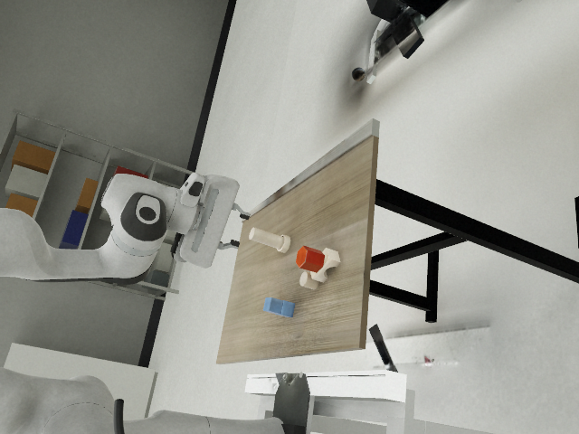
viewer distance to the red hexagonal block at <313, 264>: 36.7 inches
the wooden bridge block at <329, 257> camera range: 36.9 inches
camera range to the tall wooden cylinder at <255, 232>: 44.7 inches
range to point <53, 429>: 28.8 inches
